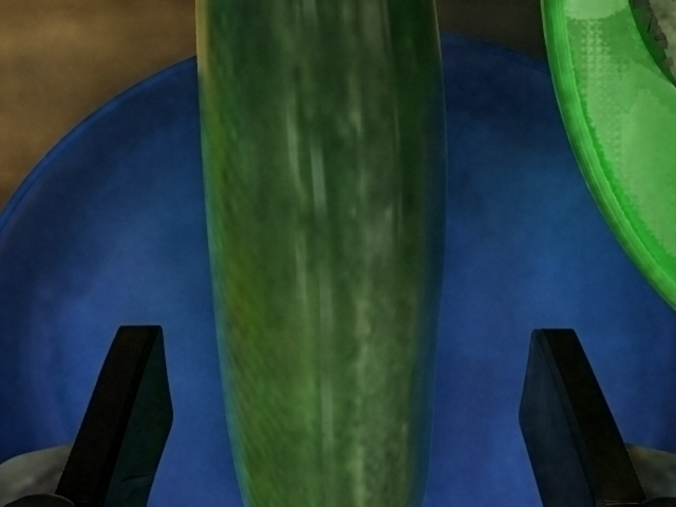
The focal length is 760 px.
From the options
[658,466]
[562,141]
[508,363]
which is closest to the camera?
[658,466]

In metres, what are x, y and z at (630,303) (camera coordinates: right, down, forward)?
(0.071, 0.012, 0.184)

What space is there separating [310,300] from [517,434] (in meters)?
0.100

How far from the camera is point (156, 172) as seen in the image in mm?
171

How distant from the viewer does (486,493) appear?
206 mm

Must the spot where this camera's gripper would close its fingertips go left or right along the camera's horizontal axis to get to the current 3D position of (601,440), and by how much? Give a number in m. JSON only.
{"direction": "right", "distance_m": 0.034}

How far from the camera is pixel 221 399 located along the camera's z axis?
194 millimetres

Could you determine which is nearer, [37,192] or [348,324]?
[348,324]

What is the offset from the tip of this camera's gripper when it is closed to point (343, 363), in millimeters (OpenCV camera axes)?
(0, 2, -5)

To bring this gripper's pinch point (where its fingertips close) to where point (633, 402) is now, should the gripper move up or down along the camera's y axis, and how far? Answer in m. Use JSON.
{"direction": "down", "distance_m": 0.021}

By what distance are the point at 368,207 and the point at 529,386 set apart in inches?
1.67

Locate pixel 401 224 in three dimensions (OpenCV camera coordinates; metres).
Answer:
(0.010, -0.005, 0.120)

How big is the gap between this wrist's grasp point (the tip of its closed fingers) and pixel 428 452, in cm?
4.3

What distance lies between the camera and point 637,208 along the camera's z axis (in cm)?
12.0

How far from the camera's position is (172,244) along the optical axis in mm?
178

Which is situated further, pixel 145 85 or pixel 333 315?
pixel 145 85

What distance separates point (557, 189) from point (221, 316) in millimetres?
83

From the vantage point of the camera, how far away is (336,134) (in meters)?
0.110

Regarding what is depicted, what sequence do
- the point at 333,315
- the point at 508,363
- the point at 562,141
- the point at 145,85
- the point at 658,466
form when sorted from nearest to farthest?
the point at 658,466, the point at 333,315, the point at 145,85, the point at 562,141, the point at 508,363

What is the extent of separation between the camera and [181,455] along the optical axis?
20.0 cm

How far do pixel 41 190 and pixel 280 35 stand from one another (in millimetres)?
79

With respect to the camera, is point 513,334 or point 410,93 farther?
point 513,334

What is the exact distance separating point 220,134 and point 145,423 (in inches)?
1.84

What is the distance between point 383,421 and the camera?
0.142 m

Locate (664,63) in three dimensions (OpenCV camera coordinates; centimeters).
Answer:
(6.9, -4.0, 15.9)

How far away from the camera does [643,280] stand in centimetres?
18.2

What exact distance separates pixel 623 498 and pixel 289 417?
6.3 centimetres
